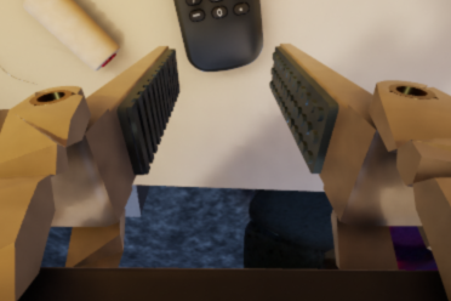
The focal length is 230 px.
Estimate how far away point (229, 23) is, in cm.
14.5
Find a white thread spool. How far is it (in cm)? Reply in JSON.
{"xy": [90, 49], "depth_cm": 14.9}
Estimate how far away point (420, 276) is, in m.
0.018
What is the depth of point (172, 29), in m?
0.167
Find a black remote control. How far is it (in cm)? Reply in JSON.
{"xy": [213, 33], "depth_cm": 14.8}
